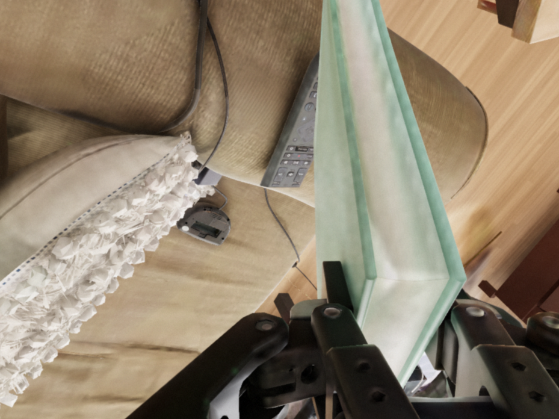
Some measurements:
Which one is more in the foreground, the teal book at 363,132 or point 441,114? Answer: teal book at 363,132
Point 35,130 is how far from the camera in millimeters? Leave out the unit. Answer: 607
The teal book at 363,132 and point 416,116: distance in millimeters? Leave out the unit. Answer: 389
